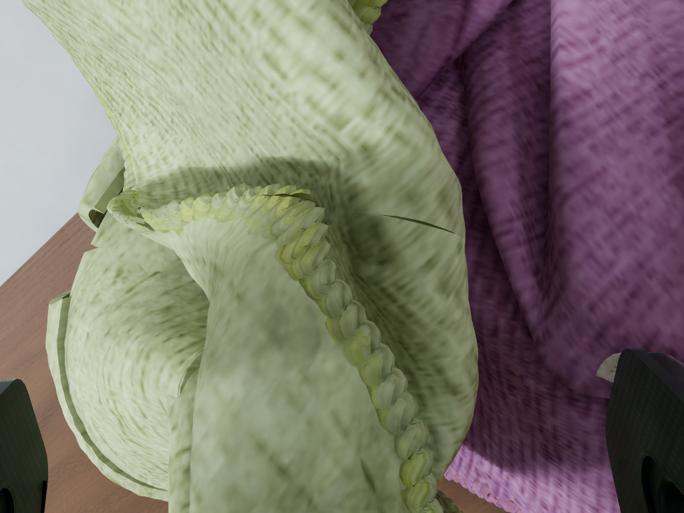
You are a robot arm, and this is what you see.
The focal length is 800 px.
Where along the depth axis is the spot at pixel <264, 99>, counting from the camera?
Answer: Around 10.9 cm
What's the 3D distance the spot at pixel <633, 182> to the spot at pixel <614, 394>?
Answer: Around 3.7 cm
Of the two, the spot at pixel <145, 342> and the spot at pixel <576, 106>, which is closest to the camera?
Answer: The spot at pixel <576, 106>
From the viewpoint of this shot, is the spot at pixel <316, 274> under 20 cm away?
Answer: Yep
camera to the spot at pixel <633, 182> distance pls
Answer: Around 11.8 cm
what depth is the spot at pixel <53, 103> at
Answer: Around 32.4 cm
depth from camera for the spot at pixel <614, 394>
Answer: Around 9.5 cm
